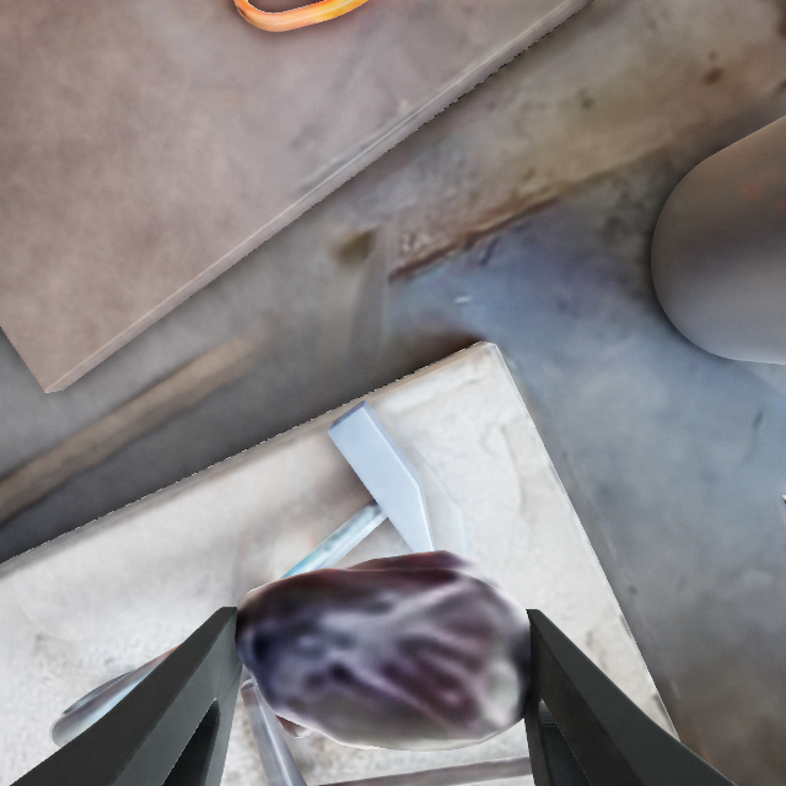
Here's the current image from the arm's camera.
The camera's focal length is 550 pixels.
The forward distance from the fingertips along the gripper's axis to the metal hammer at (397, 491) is 0.131 metres.
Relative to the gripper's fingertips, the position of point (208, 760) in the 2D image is lower.
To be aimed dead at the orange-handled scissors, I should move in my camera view up.
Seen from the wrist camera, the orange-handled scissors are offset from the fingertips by 0.052 metres left.
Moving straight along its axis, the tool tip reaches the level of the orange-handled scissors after 0.243 metres.
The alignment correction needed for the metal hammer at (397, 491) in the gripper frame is 0.005 metres right and 0.057 metres down.
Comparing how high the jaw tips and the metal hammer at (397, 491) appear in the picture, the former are lower.
